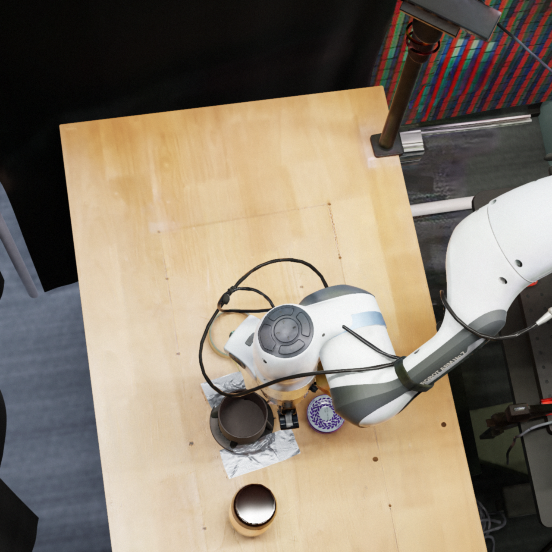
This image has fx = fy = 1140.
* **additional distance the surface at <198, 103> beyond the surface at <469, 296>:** 0.9 m
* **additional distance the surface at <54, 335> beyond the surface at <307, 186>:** 0.8 m
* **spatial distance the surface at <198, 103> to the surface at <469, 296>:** 1.0 m
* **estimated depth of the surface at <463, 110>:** 2.9 m
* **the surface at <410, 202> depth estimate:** 3.0 m
